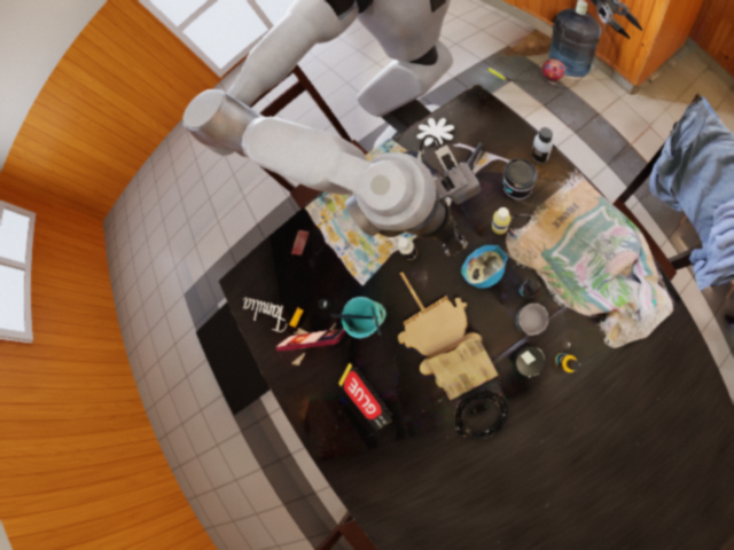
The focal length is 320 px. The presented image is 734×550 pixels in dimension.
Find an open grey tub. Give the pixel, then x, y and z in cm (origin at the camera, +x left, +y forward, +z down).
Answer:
(530, 322), at (-34.4, 60.8, 10.0)

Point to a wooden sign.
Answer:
[438, 325]

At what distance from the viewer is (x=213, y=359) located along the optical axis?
71.75 inches

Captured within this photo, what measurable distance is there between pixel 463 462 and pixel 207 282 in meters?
1.916

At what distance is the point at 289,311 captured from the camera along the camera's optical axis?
794mm

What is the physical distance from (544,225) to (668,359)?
44.7 cm

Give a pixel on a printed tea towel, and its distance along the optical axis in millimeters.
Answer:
[595, 279], 573 millimeters

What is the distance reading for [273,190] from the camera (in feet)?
6.330

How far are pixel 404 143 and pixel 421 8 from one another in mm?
359

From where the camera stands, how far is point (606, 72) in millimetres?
1357

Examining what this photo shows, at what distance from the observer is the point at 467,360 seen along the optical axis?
630 millimetres

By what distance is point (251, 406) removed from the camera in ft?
5.514

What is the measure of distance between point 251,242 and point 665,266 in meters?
2.111

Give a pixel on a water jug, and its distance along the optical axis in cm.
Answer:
[584,38], 113.2 cm

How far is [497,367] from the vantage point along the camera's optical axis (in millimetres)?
616

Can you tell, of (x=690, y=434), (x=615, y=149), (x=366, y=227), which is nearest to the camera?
(x=366, y=227)

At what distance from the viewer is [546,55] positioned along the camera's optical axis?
5.018ft

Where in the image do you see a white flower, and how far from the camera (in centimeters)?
[440,131], 75.3 centimeters

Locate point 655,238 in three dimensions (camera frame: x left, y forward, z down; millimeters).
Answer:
(-1484, 1164, -186)

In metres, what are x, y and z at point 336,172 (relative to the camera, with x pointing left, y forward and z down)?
(0.035, 0.355, -0.119)

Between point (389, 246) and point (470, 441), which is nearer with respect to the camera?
point (470, 441)

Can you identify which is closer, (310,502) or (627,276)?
(627,276)
